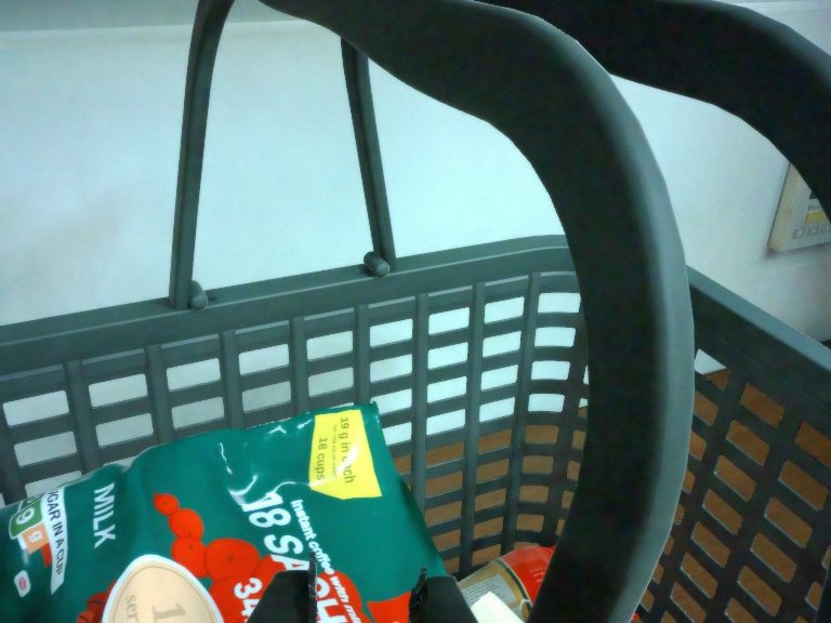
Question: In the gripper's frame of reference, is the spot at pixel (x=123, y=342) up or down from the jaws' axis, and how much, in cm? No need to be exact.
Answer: The gripper's vertical error to the spot at pixel (x=123, y=342), expressed in its own frame, is 10 cm down.

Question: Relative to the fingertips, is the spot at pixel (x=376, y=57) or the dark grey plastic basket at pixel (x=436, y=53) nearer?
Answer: Go with the dark grey plastic basket.

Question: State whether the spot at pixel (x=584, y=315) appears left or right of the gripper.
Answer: The spot at pixel (x=584, y=315)? right.

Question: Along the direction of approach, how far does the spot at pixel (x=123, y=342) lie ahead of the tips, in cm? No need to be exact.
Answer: 27 cm from the fingertips.

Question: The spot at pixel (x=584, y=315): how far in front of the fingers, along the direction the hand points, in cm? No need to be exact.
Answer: Close to 4 cm.

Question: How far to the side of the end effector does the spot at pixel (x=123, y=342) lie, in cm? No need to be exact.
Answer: Roughly 13 cm left for the spot at pixel (x=123, y=342).

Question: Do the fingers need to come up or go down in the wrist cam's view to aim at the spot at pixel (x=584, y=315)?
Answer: Move up in the image.

